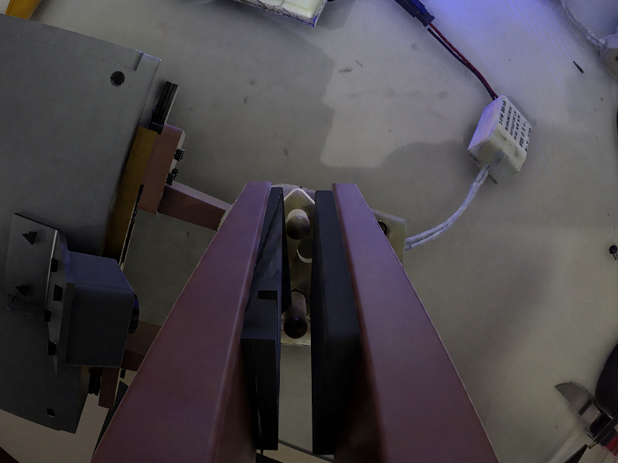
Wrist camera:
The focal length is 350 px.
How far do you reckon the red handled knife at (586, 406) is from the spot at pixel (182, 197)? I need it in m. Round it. Approximately 0.28 metres
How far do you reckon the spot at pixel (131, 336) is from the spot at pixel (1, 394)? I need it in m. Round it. Approximately 0.06 metres
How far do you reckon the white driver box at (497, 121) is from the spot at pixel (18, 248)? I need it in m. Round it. Approximately 0.18 metres
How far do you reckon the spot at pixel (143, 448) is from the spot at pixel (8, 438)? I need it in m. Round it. Approximately 1.92 metres
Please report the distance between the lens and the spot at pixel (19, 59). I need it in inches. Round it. Approximately 3 inches
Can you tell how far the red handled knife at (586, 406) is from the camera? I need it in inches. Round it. Approximately 7 inches
